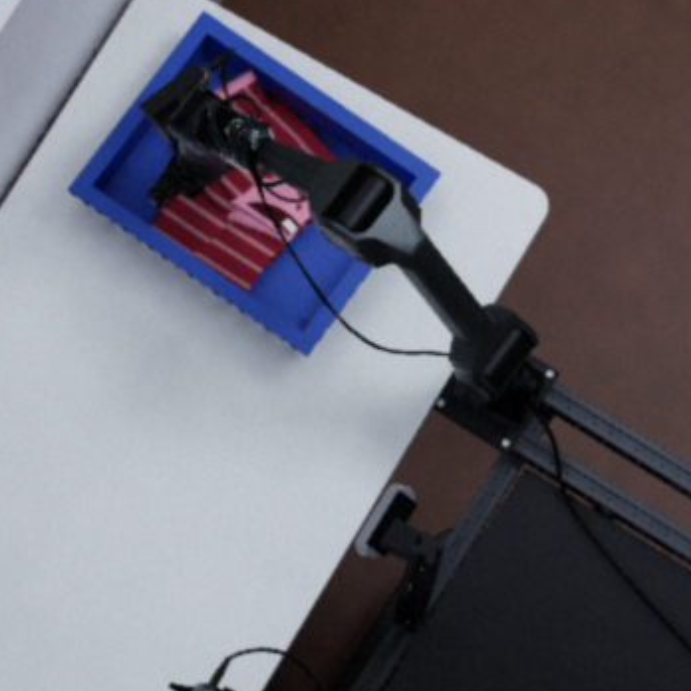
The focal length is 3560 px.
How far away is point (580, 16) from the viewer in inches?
211.74

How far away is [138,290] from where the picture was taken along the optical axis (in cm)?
448.2

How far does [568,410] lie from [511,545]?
7.17 inches

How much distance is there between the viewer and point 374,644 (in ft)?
16.215

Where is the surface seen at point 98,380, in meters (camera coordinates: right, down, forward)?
(-0.309, 0.043, 4.453)

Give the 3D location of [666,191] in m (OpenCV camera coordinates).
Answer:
(0.479, -0.230, 5.315)

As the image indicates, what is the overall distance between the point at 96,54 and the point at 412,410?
632 millimetres

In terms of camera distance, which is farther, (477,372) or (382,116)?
(382,116)

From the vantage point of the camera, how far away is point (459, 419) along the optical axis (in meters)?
4.396

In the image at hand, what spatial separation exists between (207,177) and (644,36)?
1212mm

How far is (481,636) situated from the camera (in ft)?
14.319

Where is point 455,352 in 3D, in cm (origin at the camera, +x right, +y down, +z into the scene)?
(13.1, 0.8, 423.4)

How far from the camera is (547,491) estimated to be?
441.0 cm

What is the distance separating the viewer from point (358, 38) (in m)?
5.361

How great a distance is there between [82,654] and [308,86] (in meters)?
0.764

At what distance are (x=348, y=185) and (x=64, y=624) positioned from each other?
0.689 metres

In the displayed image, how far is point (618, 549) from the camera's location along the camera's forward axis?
14.420 ft

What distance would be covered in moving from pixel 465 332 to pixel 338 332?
31.3 cm

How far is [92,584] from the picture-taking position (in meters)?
4.391
